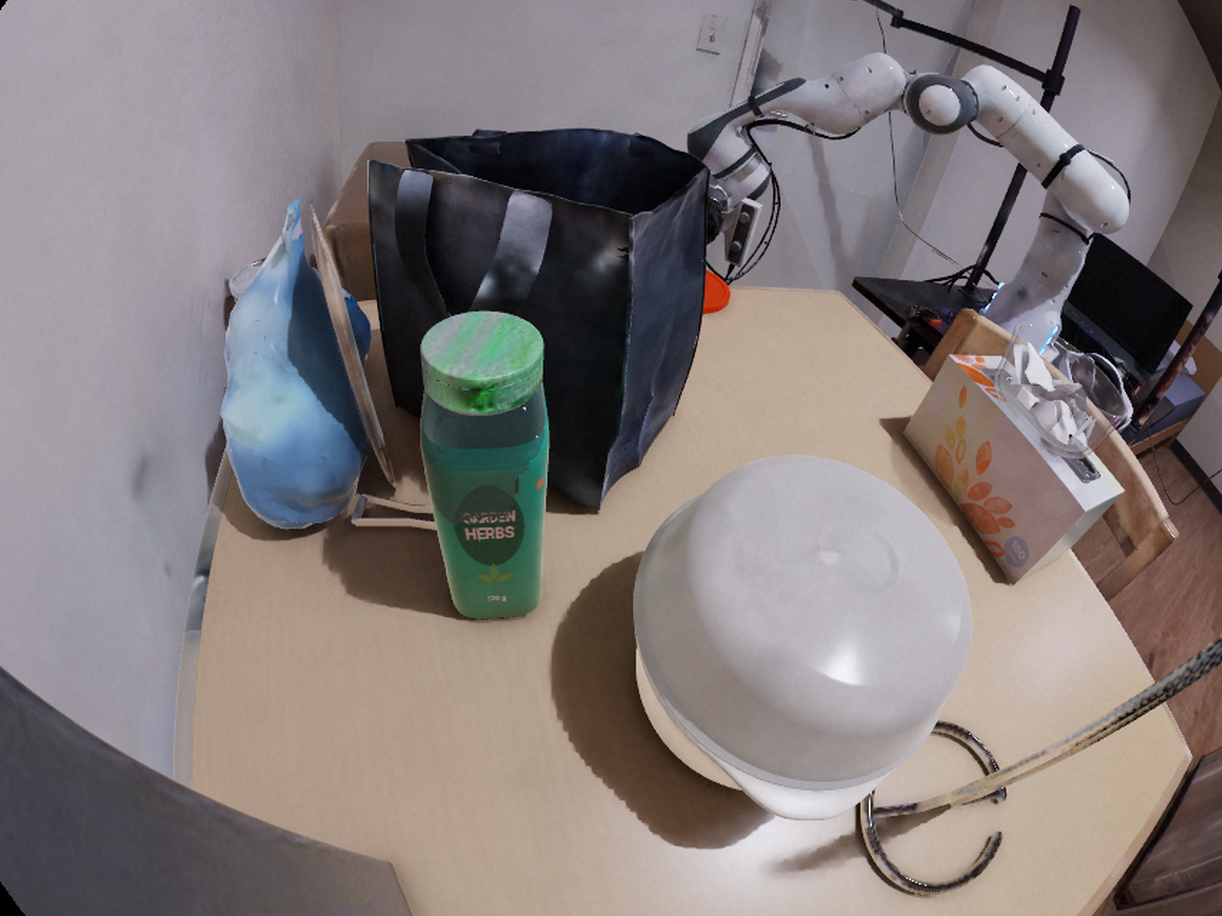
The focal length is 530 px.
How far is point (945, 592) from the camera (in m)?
0.236
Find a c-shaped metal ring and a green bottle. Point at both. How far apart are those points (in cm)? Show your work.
C-shaped metal ring: at (958, 796), depth ≈ 23.7 cm
Green bottle: at (500, 578), depth ≈ 30.6 cm
Gap in the image plane ≈ 31.7 cm
Depth gap = 30.6 − 23.7 = 6.9 cm
Distance = √(gap in the image plane² + depth gap²) = √(31.7² + 6.9²) = 32.4 cm
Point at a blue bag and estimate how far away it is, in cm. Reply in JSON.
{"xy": [312, 445], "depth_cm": 31.1}
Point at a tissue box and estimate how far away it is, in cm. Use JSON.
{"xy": [1008, 499], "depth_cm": 43.7}
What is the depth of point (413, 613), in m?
0.335
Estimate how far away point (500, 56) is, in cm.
100.0
